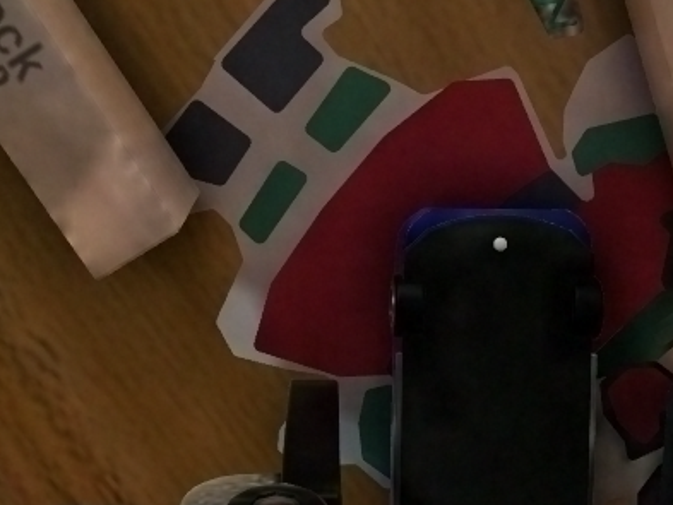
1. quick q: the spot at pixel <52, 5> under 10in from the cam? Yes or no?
yes
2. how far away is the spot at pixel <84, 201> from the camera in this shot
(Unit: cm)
Around 15.0cm.
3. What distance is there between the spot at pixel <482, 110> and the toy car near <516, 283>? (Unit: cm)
I'd say 2.8cm.
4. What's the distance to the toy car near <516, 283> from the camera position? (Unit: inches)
Maybe 6.7in.
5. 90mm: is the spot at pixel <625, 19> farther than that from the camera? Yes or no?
yes
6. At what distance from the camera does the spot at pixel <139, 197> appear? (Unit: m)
0.150m or so.
